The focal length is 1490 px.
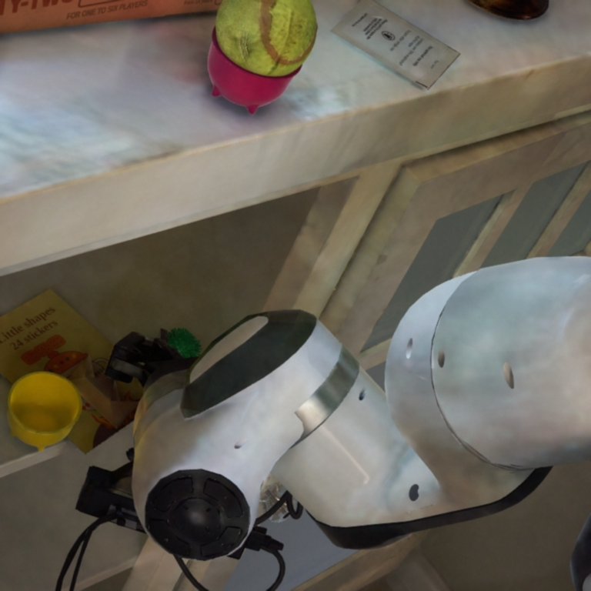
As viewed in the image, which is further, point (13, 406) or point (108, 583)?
point (108, 583)

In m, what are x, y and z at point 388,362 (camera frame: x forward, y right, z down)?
(0.814, 0.051, 0.036)

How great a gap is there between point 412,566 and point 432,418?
4.323 ft

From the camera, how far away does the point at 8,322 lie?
4.181 ft

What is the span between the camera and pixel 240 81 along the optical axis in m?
0.923

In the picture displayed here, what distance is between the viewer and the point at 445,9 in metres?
1.120

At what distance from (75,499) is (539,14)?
70.3 cm

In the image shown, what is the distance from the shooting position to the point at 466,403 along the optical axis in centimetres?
75.1

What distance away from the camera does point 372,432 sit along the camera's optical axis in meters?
0.996

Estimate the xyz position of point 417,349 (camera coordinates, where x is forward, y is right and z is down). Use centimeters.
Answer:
(78.5, 6.4, 2.9)

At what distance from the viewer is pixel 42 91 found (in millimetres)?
893

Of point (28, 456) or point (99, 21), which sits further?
point (28, 456)

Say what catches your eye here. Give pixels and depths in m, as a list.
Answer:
- yellow cup (55,409): 1.221 m
- wipe packet (379,38): 1.053 m
- small brown faceted ornament (104,402): 1.232 m

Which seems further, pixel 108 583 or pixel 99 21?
pixel 108 583

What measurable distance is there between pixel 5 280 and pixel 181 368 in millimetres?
251

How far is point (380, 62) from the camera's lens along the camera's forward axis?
104.2 centimetres

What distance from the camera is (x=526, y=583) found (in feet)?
6.310

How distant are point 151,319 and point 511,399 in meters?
0.661
